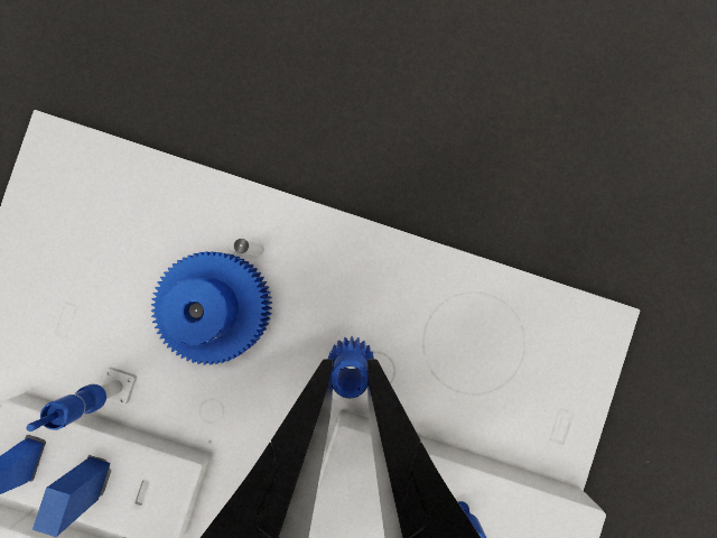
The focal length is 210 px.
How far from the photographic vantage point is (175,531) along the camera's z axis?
0.116 metres

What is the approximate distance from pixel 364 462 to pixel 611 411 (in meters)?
0.158

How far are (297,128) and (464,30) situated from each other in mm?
123

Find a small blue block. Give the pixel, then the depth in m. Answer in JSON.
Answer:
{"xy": [21, 463], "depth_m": 0.109}

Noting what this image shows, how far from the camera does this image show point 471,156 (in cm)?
13.4

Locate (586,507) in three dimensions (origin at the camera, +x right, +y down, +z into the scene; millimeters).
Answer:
(122, 127, 112)

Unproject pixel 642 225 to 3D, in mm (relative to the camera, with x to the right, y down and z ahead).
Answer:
(180, -27, 134)

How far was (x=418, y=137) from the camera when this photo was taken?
13.4cm

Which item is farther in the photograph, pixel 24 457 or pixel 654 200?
pixel 654 200

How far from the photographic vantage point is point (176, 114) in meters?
0.133

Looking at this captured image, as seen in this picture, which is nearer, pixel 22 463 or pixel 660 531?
pixel 22 463

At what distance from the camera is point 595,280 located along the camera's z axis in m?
0.133

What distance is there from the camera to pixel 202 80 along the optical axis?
13.3 centimetres

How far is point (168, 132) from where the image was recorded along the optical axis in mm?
133

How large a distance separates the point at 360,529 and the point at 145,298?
0.578 ft

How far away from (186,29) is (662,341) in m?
0.360

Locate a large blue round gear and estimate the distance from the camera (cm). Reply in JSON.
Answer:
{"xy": [192, 337], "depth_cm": 10.5}

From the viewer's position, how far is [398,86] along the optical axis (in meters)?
0.134
